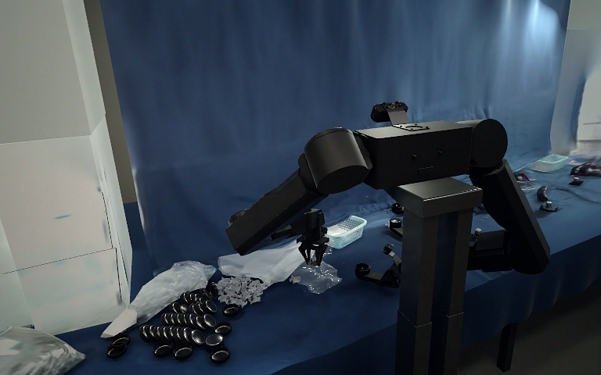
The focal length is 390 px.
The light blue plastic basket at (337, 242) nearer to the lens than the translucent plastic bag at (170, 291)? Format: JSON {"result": false}
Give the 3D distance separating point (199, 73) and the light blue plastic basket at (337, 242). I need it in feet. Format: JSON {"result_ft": 2.9}
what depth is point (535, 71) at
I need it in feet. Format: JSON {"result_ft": 7.5}
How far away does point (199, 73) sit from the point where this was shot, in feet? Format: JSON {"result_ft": 4.4}
